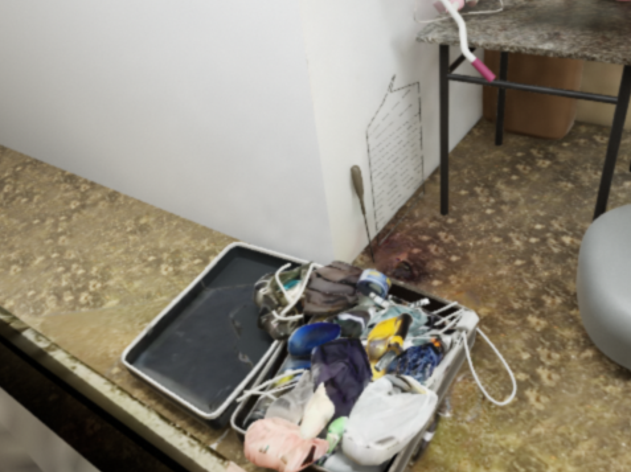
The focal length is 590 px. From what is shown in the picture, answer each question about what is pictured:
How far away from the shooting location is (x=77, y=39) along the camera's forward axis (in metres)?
2.259

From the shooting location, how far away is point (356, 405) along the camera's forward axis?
1.514 m

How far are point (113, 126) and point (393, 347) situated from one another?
1588 millimetres

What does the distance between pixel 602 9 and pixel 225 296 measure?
4.992 feet

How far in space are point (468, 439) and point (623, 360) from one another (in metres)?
0.464

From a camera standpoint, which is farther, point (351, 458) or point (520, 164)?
point (520, 164)

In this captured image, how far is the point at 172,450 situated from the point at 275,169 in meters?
0.938

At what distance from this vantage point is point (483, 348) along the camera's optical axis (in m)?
1.838

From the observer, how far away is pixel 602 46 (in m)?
1.634

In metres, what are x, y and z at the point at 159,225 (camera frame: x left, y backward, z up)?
(0.684, -2.562, 0.046)

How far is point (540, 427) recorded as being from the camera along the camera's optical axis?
161.6cm

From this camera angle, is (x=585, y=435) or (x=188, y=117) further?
(x=188, y=117)

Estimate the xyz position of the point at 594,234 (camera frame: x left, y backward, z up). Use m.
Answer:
(-0.817, -1.775, 0.004)

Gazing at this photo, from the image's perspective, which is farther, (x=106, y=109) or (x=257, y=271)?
(x=106, y=109)

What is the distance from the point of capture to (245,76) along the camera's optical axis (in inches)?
71.65

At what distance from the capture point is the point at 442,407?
1.700 meters

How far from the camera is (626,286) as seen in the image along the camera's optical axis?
159.5cm
